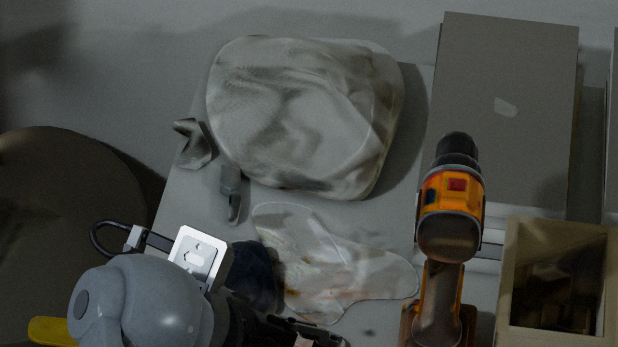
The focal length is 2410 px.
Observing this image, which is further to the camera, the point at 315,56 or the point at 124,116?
the point at 124,116

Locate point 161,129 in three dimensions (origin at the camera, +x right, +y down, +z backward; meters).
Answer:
(-0.182, -0.054, -2.996)

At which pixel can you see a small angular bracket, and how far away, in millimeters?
(199, 153), 2531 millimeters

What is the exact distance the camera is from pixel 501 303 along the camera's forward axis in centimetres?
225.4

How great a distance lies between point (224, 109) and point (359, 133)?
0.16 meters

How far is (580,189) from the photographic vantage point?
2539 millimetres

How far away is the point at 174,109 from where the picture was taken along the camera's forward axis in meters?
2.97

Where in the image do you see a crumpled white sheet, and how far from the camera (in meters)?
(303,255), 2.422 meters

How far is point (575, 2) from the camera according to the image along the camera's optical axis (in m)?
2.79

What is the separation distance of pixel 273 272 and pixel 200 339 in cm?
65.1

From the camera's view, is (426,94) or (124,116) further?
(124,116)

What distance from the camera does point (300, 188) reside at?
2495 mm

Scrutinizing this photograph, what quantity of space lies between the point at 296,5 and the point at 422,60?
0.16 meters

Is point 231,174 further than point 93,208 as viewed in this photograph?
No

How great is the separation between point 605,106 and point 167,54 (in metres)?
0.58

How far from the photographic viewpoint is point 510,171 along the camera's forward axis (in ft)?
7.91

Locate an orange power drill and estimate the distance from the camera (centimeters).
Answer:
(439, 219), 213.8 centimeters

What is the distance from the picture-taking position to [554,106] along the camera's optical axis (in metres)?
2.50

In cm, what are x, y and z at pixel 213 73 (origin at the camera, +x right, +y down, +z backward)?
(-10.5, -10.9, -263.8)

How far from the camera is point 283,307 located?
2.37m
